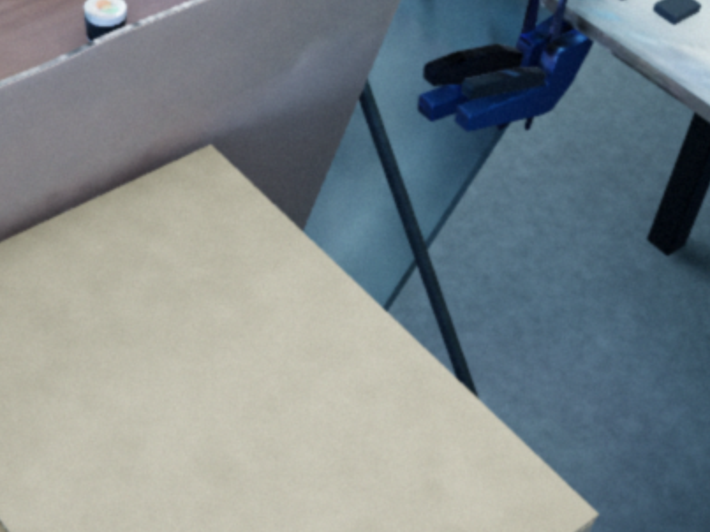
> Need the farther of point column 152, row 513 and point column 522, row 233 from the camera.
Point column 522, row 233 is the farther one.
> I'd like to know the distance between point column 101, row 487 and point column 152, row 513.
0.03 metres or so.
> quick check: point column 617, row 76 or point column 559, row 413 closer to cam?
Point column 559, row 413 is in front.
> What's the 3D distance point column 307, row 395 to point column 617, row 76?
Approximately 1.47 metres.
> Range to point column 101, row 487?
Looks like 0.81 metres.
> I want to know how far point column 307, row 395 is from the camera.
0.87 metres.
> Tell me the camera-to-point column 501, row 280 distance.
1.90 metres from the camera.
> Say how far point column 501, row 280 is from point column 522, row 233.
I'd say 0.10 metres.
